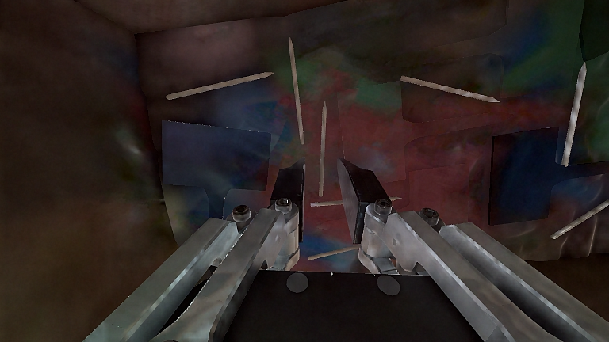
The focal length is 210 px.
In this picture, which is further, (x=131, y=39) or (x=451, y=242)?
(x=131, y=39)

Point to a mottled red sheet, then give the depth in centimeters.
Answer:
(380,142), 13.3 centimeters

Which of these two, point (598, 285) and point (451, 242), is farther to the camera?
point (598, 285)

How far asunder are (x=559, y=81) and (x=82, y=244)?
0.854 feet

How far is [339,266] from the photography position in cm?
15.8

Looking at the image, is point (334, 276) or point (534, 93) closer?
point (334, 276)

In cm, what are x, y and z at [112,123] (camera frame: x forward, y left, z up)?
(10.3, 9.4, 2.4)

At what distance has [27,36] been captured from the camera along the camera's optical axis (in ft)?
0.231

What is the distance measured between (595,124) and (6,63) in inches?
11.30

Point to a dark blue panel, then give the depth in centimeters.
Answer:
(219,158), 12.9 centimeters

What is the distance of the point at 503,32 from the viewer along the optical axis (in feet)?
0.378

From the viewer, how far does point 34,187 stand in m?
0.076

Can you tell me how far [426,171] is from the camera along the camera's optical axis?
0.136 m

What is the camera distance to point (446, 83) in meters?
0.129

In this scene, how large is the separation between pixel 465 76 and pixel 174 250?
219 mm

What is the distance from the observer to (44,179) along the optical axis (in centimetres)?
7.9

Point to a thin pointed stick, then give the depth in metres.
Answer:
[572, 124], 0.127 metres

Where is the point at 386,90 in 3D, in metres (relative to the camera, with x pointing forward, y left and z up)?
(0.125, -0.049, 0.048)

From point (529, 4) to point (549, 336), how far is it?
0.163 metres

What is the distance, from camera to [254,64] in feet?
0.413
